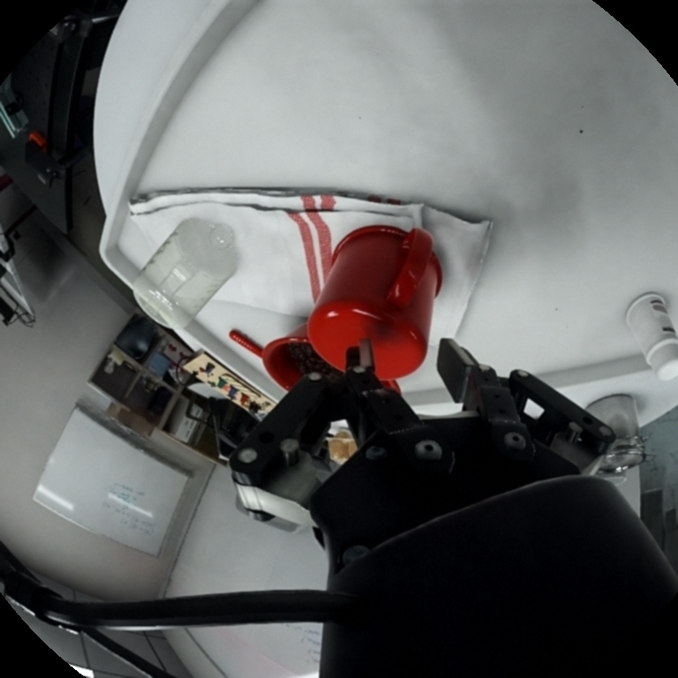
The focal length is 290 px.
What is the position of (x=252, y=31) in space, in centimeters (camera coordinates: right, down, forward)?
(-5.6, -19.7, 10.5)

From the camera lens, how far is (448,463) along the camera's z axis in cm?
6.3

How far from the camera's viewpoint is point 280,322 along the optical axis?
0.355m

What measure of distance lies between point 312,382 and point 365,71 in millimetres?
177

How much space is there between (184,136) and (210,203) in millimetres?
68

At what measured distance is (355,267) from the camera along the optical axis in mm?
178

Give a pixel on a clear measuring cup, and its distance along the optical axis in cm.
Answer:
(195, 282), 22.7 cm

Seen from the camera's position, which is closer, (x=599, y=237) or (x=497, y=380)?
(x=497, y=380)

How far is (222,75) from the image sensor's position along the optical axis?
134mm

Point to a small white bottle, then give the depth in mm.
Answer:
[646,320], 146 mm

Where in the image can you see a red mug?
[370,288]

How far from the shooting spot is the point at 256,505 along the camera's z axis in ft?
0.246

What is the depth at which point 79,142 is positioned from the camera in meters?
0.672

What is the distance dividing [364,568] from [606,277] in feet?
0.864

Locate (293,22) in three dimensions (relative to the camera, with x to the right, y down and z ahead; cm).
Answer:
(-2.7, -19.0, 9.9)

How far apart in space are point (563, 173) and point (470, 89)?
7.9 centimetres

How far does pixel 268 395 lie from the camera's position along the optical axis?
50.5cm

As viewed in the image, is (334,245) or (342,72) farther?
(334,245)

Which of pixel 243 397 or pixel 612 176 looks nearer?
pixel 612 176

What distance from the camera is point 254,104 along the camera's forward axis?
15.2cm
